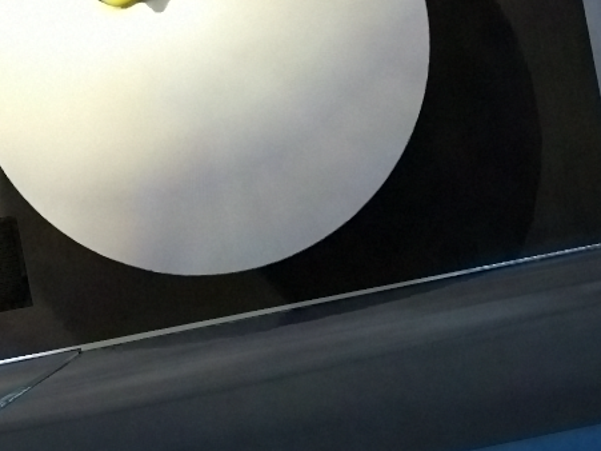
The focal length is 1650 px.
Which is at a greater distance from the camera, the spot at pixel column 479, row 102 or the spot at pixel column 479, row 299?
Answer:
spot at pixel column 479, row 102
Camera-to-spot at pixel column 568, row 42 range in cm? Digits only.
Answer:
431
Could you work out the distance between the spot at pixel column 599, row 228 and the spot at pixel column 505, row 62 in cm? Digits only.
Answer:
50
Tell me how far into the scene the spot at pixel column 505, row 62 sits, measured from the camera. (Unit: cm) Digits only.
Answer:
431
